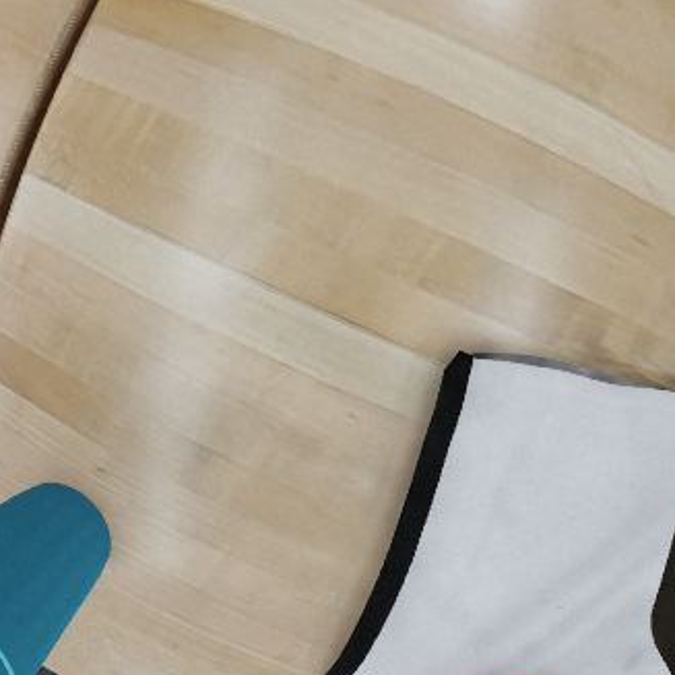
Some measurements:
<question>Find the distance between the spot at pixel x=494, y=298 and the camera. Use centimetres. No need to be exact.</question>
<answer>24cm</answer>
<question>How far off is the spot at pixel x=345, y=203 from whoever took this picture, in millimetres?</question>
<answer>233mm</answer>
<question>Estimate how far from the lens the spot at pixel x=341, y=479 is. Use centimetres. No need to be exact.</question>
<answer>26cm</answer>
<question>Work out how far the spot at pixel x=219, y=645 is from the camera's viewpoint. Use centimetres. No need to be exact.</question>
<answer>28cm</answer>
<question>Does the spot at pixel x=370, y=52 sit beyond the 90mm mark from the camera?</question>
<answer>yes</answer>
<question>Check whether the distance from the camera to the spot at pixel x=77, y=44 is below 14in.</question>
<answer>yes</answer>
